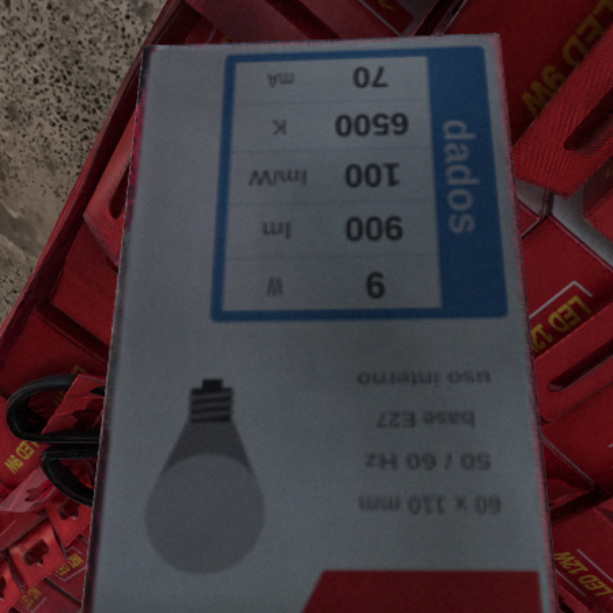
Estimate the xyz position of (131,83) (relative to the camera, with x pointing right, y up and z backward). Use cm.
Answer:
(-5.5, 7.0, -24.3)

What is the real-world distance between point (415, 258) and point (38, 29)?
4.705ft

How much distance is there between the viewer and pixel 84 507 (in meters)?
0.36

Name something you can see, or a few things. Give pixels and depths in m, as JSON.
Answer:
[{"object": "box", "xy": [256, 492], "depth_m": 0.096}]

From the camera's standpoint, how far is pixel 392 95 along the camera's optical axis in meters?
0.12

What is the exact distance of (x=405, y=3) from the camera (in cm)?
23.2

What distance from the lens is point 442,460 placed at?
0.317ft

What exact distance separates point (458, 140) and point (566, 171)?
0.349ft

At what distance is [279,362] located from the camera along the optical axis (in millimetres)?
104

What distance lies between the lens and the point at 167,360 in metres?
0.10

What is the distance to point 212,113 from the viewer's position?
122mm

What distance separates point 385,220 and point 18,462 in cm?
31.9

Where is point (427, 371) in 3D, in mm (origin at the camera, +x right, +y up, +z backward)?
(17, -9, -102)

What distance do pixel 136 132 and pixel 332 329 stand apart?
0.05m

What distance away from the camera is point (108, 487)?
0.321ft

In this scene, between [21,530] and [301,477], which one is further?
[21,530]
